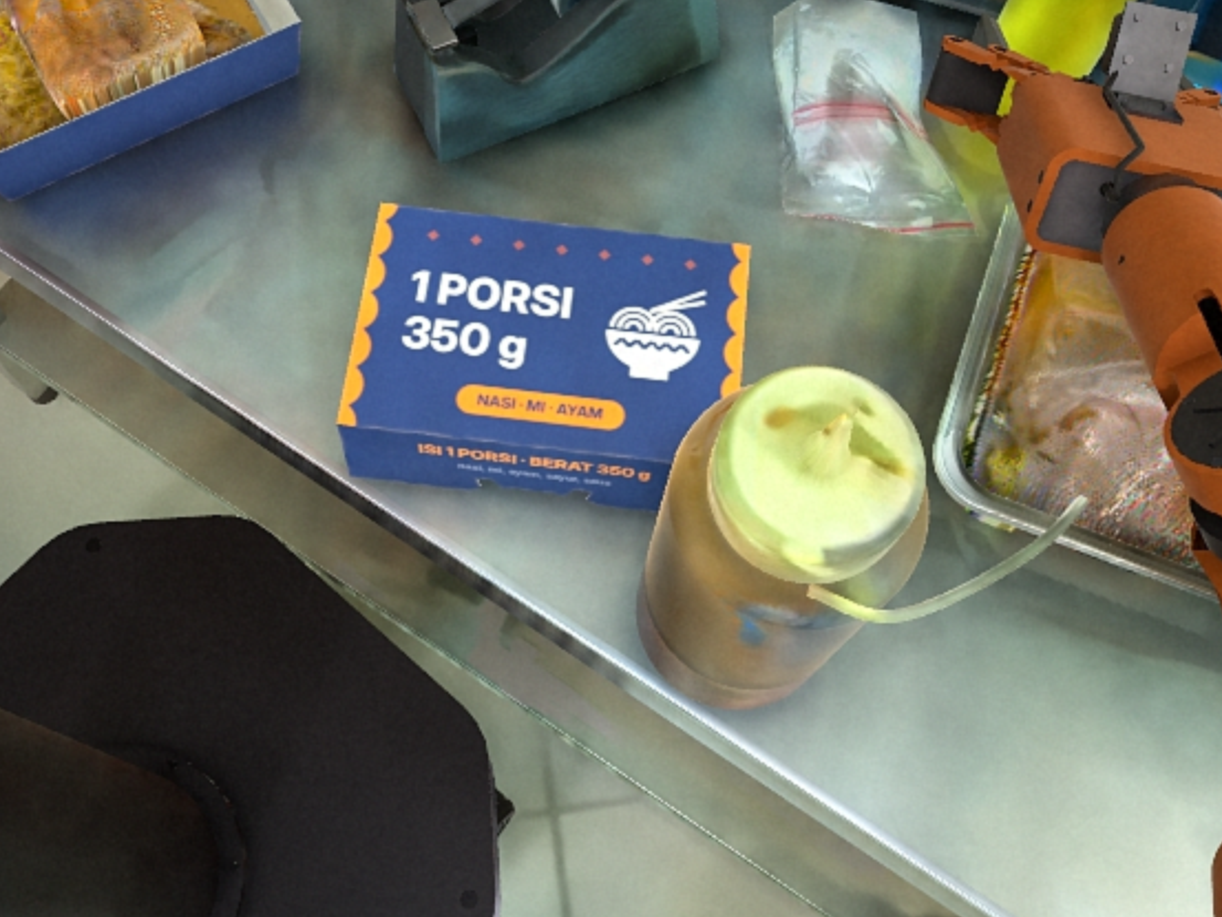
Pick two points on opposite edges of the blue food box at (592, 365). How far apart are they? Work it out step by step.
True size ≈ 17.2 cm
Edges: (353, 338), (739, 382)
Apparent size = √((739 - 353)² + (382 - 338)²) = 388 px
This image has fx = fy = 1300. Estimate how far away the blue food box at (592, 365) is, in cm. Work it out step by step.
Distance from the camera = focal length · true size / apparent size = 1300 · 17.2 / 388 = 57.6 cm
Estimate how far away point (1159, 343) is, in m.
0.374
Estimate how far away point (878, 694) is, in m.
0.571
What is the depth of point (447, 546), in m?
0.590
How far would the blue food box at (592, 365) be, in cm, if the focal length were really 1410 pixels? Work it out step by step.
Distance from the camera = focal length · true size / apparent size = 1410 · 17.2 / 388 = 62.5 cm
